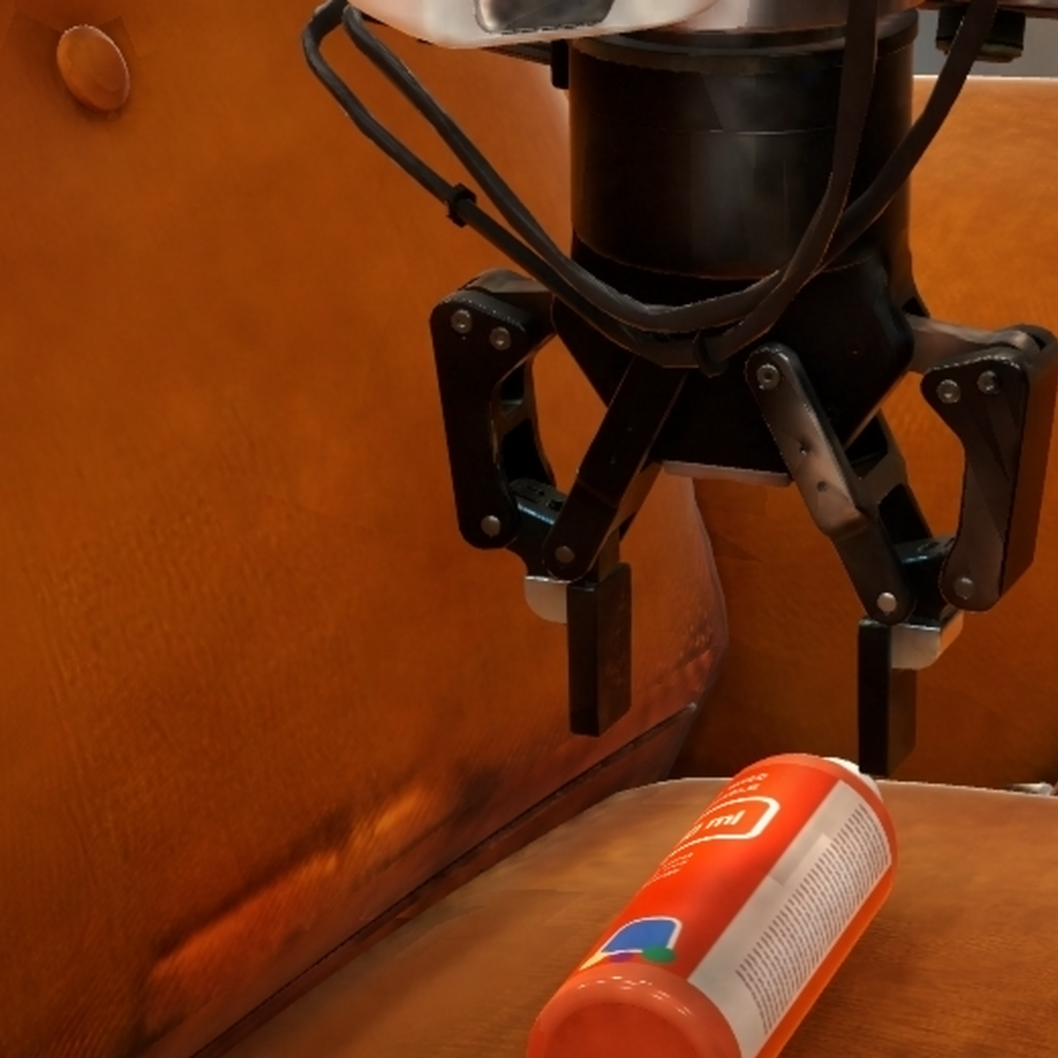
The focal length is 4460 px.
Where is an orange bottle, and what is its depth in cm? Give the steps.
Position in the image: (772, 935)
Edges: (631, 900), (797, 1025)
Apparent span = sqrt((797 - 631)^2 + (1025 - 900)^2) = 208 px
Physical span: about 4.8 cm
Depth = focal length * physical span / apparent span = 4460 * 4.8 / 208 = 102.9 cm
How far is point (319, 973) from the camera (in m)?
1.138
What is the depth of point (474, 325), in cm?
99.7
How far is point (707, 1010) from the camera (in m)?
0.989
